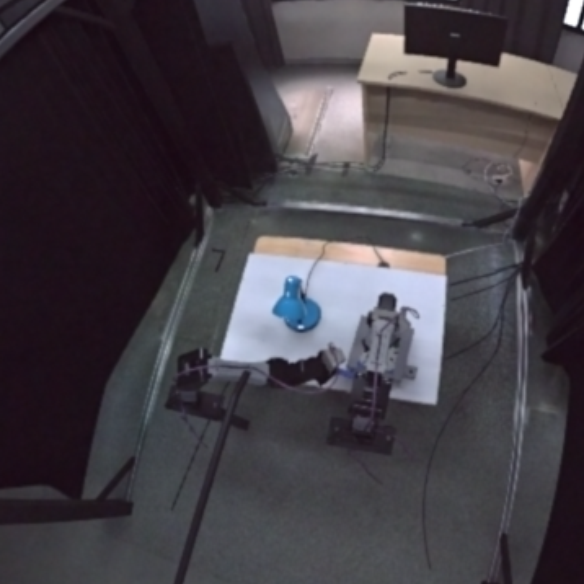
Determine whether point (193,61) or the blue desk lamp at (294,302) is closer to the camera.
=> The blue desk lamp at (294,302)
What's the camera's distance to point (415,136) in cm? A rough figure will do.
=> 222 centimetres
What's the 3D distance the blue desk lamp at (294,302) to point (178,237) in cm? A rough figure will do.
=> 134 centimetres
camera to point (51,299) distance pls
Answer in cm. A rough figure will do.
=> 142 centimetres
